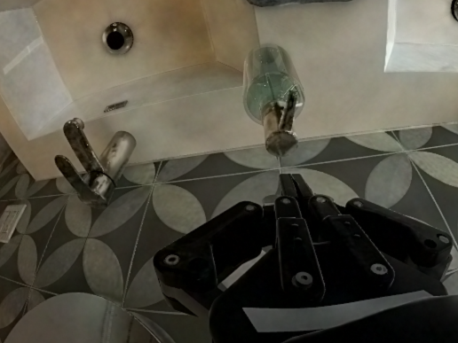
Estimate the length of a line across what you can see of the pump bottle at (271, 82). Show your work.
Real size ≈ 6.1 cm
Opposite edges: (243, 88), (298, 78)
Size in the image = √((298 - 243)² + (88 - 78)²) = 56 px
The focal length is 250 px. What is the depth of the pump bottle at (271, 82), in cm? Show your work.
Depth = focal length · real size / size in the image = 250 · 6.1 / 56 = 27.2 cm
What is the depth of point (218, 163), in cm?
43.7
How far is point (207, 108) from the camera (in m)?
0.398
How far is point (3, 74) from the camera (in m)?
0.314
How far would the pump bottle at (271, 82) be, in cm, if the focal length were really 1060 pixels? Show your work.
Depth = focal length · real size / size in the image = 1060 · 6.1 / 56 = 115.5 cm
